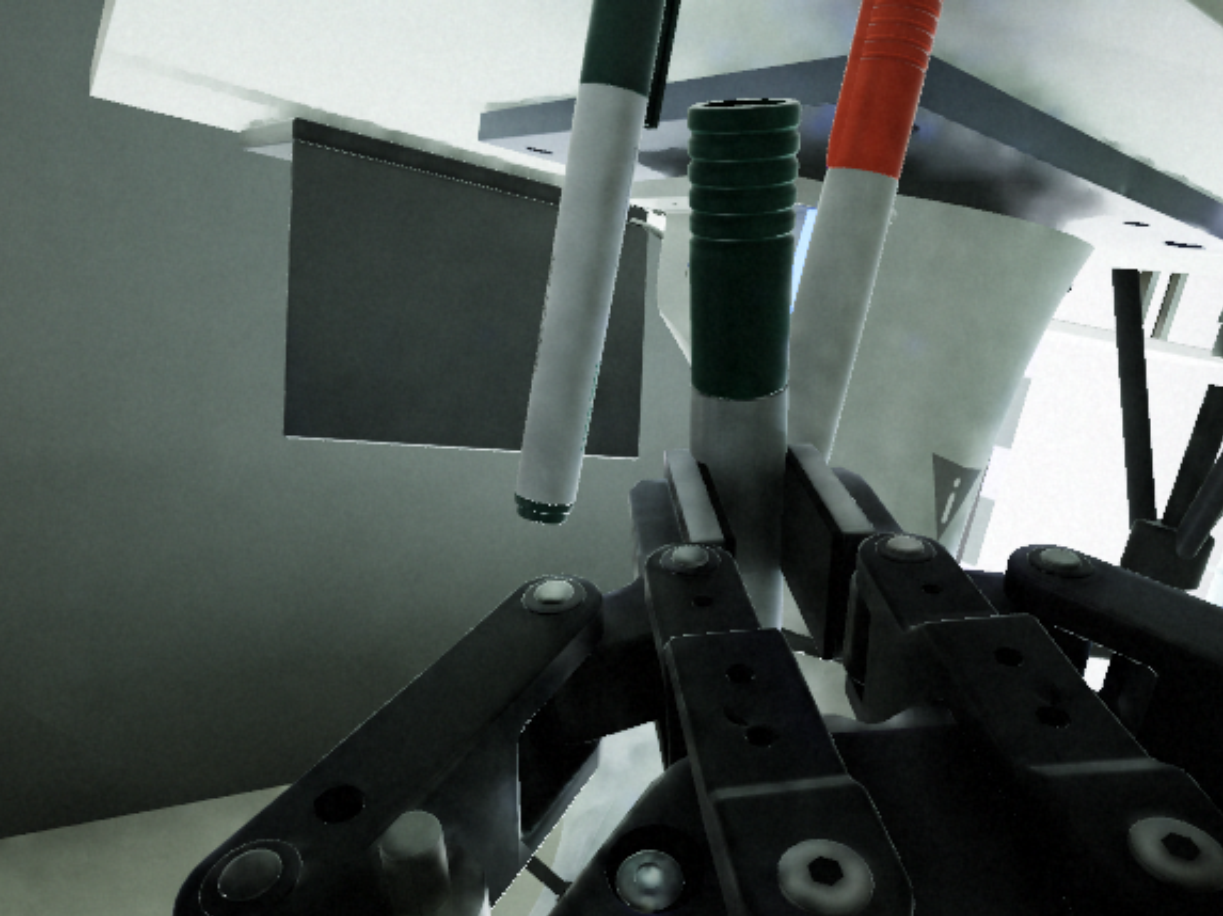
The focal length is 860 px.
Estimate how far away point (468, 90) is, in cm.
42.6
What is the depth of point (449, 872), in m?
0.08
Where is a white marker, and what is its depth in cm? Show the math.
Pixel: (590, 227)
Edges: (541, 522), (614, 85)
Size in pixels = sqrt((614 - 541)^2 + (522 - 85)^2) = 443 px
True size: about 10.9 cm
Depth = focal length * true size / size in pixels = 860 * 10.9 / 443 = 21.2 cm
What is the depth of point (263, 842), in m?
0.07
